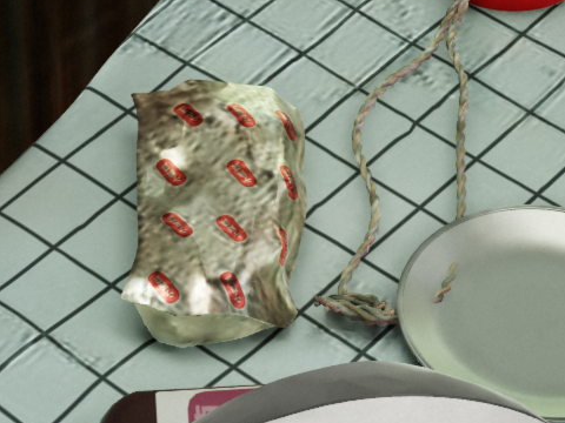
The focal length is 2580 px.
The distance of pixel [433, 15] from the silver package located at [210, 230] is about 23 centimetres.
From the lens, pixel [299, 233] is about 119 centimetres away.
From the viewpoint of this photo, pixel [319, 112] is 127 centimetres away.
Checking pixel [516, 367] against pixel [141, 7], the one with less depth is pixel [516, 367].
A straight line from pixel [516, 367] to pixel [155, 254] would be 17 centimetres long.
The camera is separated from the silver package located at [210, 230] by 116 centimetres.
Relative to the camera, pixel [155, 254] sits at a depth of 115 centimetres.
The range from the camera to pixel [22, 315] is 116 centimetres.
